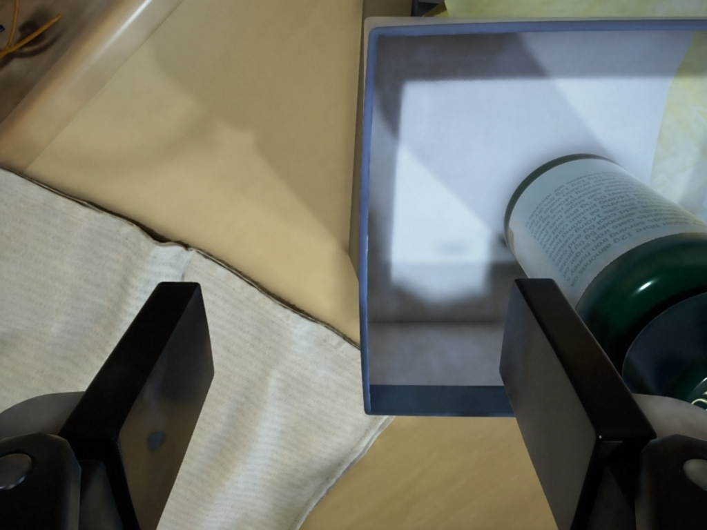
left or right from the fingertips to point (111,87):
left
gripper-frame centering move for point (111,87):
left: 12.9 centimetres / up: 1.2 centimetres
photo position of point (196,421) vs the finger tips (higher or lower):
lower
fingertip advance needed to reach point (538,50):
10.4 centimetres
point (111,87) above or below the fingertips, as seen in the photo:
above
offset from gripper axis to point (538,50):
right: 6.2 centimetres / up: 3.9 centimetres
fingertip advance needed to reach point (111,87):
20.2 centimetres
